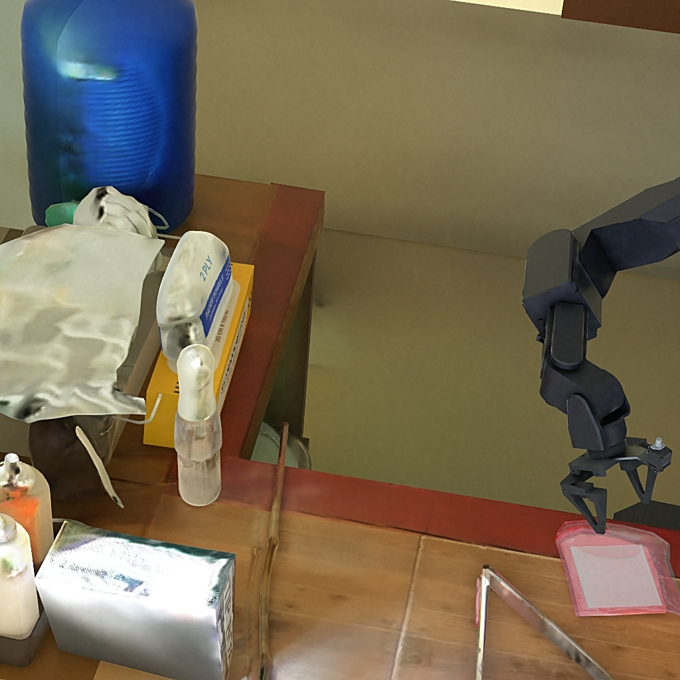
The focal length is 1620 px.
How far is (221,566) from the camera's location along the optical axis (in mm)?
2132

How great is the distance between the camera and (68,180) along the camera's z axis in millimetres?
2858

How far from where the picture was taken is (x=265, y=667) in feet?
7.240

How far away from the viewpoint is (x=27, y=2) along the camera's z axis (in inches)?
109.46

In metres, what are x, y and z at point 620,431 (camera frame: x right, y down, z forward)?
(0.382, 0.124, 2.207)

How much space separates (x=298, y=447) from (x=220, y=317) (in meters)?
0.885

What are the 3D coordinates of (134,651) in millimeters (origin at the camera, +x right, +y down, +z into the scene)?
(-275, 417, 2169)

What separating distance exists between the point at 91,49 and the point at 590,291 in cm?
93.7

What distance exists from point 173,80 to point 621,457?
1.084 meters

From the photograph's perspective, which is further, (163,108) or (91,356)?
(163,108)

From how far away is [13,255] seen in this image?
2610 mm

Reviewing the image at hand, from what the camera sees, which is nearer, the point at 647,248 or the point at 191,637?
the point at 191,637

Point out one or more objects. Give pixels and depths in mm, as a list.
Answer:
- clear spray bottle (202,411): 2339 mm
- long wooden stick (279,485): 2491 mm
- silver box (107,575): 2105 mm

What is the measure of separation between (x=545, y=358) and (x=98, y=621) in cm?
71.1

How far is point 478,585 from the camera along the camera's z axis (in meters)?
2.344

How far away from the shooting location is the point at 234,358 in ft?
8.806

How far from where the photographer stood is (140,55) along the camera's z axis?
272.1 centimetres

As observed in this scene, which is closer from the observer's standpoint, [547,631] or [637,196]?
[547,631]
